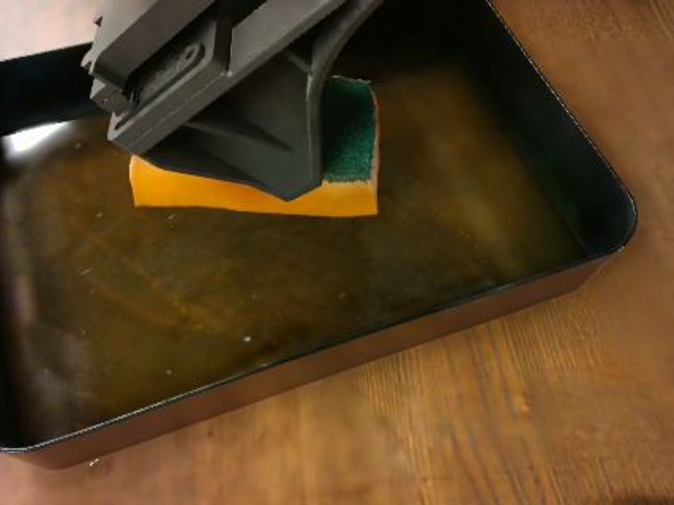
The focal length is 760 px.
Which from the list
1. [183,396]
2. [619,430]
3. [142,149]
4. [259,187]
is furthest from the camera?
[619,430]

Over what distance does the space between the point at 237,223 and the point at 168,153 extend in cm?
9.9

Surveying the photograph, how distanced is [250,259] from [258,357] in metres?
0.047

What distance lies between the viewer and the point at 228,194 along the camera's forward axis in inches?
11.47

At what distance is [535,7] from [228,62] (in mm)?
289

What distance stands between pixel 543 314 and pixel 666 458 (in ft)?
0.247

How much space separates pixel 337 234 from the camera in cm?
34.4

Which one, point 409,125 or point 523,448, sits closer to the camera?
point 523,448

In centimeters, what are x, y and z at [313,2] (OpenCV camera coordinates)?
(-0.6, -6.4, 19.6)

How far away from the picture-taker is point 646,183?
14.77 inches

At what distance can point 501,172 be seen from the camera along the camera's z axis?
366 millimetres

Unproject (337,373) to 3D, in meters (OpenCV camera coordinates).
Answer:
(0.000, 0.049, 0.310)

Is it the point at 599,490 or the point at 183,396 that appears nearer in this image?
the point at 183,396

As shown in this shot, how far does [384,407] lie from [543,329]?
80mm

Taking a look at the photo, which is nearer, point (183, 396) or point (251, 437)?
point (183, 396)

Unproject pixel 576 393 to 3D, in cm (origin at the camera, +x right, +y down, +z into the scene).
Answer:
(9.9, 5.8, 31.3)

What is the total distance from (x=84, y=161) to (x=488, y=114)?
0.656 ft

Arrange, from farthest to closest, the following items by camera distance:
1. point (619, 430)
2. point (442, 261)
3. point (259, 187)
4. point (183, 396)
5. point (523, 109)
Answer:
point (523, 109)
point (442, 261)
point (619, 430)
point (259, 187)
point (183, 396)

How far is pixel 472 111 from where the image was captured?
1.273 ft

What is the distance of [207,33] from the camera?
0.731 feet

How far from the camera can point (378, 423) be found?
0.995 feet

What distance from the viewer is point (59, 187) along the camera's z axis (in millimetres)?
354

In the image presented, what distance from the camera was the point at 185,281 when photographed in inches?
12.92
